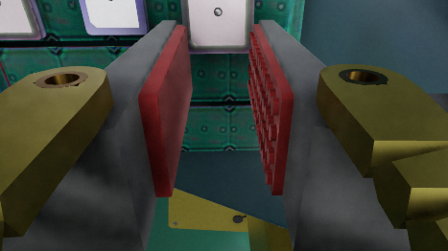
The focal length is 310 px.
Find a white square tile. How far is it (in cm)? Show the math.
Location: (202, 5)
Edge pixels: (181, 13), (254, 13)
Size in pixels = 254 - 181 = 73 px
Physical size: about 2.1 cm
Distance from the camera = focal length * physical size / size in pixels = 310 * 2.1 / 73 = 8.9 cm
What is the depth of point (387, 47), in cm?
12.3
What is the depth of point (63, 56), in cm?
11.6
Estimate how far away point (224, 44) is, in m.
0.095
